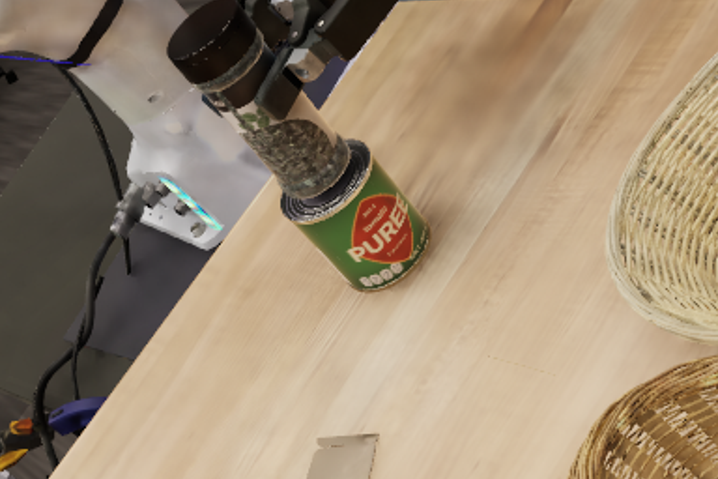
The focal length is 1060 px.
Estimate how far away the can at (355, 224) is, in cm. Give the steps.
Actual size ≈ 6.4 cm
Endpoints: (321, 254), (400, 187)
Apparent size = √((400 - 321)² + (254 - 187)²) = 104 px
Depth = focal length · actual size / apparent size = 1060 · 6.4 / 104 = 65.2 cm
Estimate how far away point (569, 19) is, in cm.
73.3
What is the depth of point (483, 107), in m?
0.73
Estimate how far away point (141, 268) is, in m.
1.09
